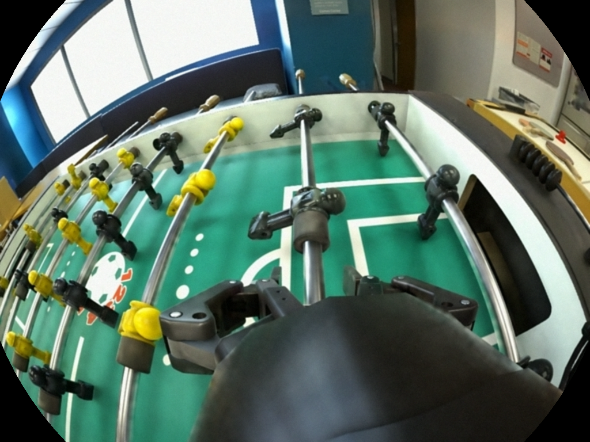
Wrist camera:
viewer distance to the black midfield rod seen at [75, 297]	0.160 m
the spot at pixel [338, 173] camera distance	0.373 m
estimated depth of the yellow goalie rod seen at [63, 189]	0.477 m
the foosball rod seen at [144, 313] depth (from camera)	0.129 m
